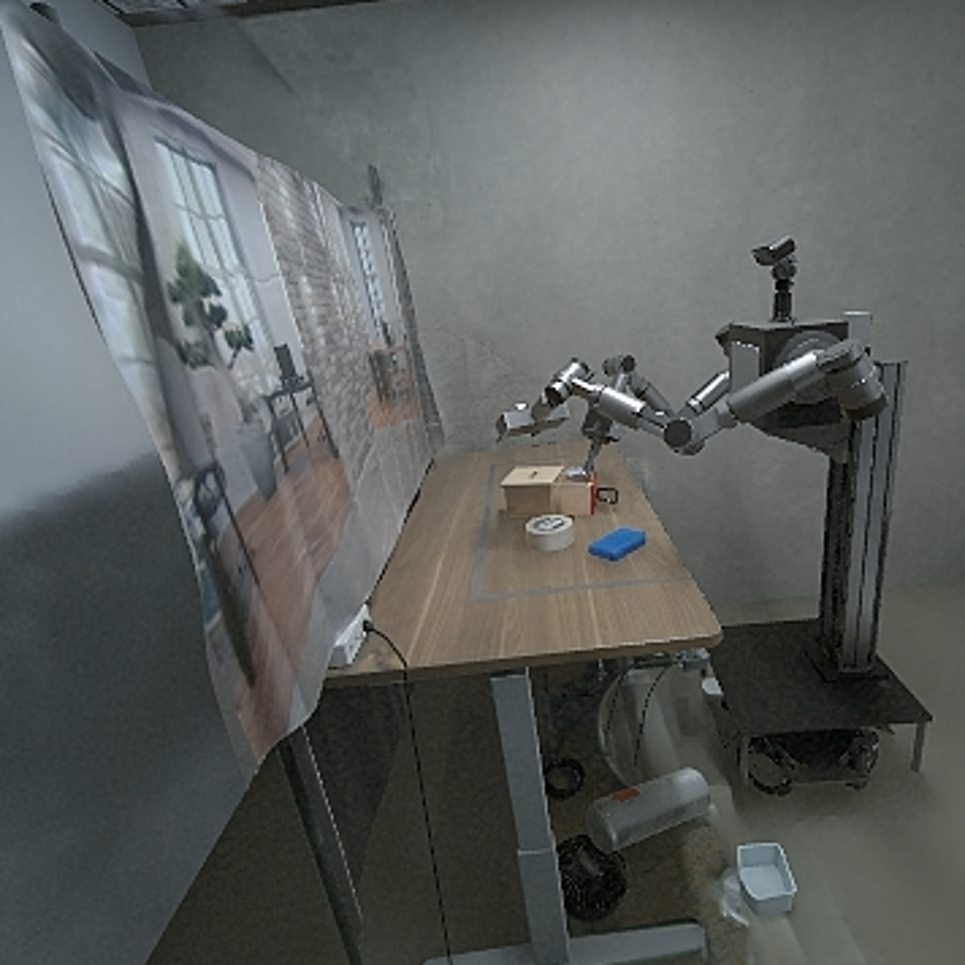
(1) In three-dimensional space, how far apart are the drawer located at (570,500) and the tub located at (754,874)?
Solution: 3.5 feet
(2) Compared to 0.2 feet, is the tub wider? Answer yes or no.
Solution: Yes
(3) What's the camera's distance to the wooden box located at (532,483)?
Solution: 5.1 feet
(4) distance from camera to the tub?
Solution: 4.8 feet
